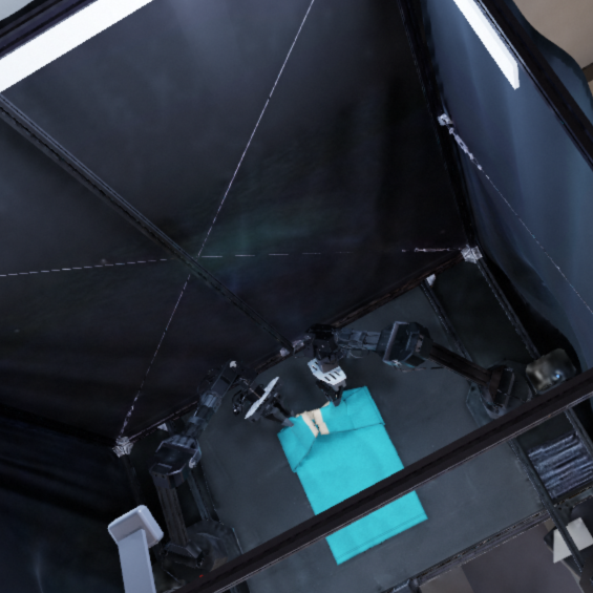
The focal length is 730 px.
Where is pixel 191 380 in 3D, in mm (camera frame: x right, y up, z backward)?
(-291, -240, -2104)

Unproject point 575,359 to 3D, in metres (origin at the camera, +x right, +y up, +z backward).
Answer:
(0.765, -0.171, -1.933)

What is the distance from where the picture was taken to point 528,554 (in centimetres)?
243.2

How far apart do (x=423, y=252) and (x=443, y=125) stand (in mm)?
549

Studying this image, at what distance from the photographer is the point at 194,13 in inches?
44.82

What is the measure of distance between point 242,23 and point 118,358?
93.4cm

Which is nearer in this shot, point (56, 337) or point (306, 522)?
point (306, 522)

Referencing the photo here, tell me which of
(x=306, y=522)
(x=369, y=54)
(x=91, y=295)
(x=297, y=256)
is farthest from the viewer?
(x=297, y=256)

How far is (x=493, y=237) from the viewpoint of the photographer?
1666 mm

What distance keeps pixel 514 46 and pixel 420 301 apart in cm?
134.9

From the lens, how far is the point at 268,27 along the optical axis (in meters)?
1.209

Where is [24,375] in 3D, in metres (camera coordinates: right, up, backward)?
(-0.610, -0.185, -1.748)

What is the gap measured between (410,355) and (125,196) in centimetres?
67.8

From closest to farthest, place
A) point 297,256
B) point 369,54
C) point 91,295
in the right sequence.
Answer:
point 369,54 → point 91,295 → point 297,256

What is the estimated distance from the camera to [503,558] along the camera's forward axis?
245.6 cm

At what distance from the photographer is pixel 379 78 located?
1.380m

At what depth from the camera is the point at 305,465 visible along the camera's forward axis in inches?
79.99

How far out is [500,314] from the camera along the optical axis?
2.004 meters

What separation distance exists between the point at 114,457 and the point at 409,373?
0.907m

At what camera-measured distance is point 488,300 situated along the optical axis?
6.658 ft

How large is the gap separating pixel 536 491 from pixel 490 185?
0.860 metres

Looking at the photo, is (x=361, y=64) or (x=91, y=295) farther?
(x=91, y=295)
